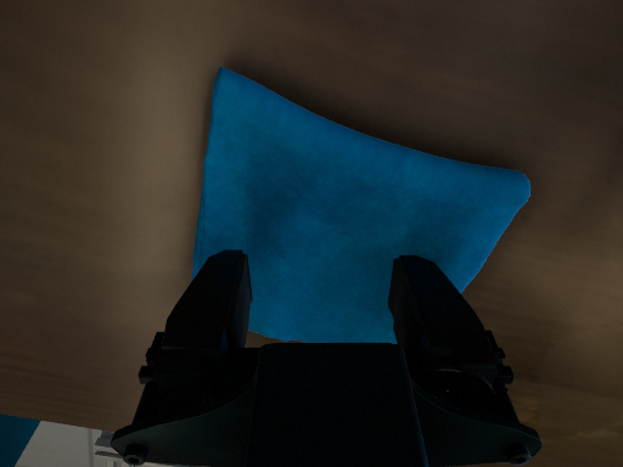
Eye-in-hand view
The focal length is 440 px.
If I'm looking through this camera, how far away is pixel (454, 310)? About 125 millimetres.
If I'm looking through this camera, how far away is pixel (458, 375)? About 104 millimetres.
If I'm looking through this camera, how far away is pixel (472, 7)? About 132 millimetres.
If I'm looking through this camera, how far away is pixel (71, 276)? About 194 millimetres.
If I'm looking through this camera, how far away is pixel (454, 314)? About 123 millimetres.
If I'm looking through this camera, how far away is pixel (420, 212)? About 153 millimetres.
